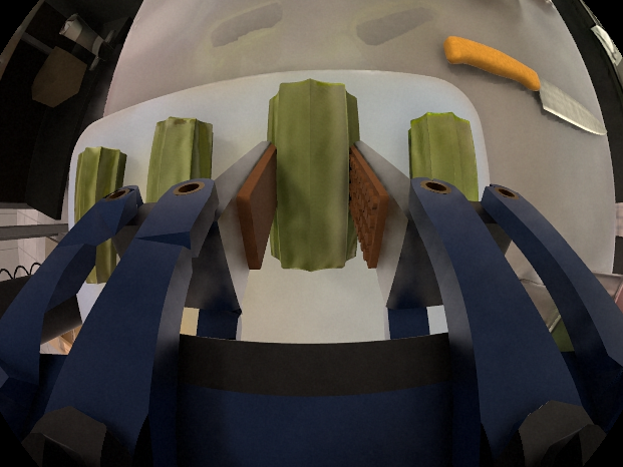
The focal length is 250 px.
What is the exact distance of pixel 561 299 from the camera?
19 millimetres

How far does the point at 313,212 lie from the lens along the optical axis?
81 mm

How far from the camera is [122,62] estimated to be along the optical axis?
0.162 meters

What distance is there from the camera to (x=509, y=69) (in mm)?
144

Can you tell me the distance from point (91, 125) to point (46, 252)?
1.703 metres

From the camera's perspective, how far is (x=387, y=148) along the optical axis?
5.44 inches

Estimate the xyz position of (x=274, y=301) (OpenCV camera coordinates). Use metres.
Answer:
(-0.022, 0.040, 0.142)

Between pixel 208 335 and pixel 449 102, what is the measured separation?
0.186 metres

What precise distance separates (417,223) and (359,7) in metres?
0.248

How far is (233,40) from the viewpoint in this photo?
0.163 metres

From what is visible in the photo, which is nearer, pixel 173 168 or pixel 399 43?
pixel 173 168

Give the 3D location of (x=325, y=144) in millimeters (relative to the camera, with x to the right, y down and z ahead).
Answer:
(5, -30, 79)

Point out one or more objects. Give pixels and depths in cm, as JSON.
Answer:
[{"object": "knife", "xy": [476, 52], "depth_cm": 14.1}, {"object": "green gourd segment", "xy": [320, 119], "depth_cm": 7.7}]

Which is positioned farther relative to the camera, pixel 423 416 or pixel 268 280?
pixel 268 280

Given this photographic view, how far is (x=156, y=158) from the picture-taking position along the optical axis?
106 millimetres

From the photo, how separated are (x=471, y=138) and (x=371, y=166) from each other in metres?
0.088

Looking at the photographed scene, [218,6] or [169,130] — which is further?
[218,6]

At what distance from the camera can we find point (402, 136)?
13.8 centimetres
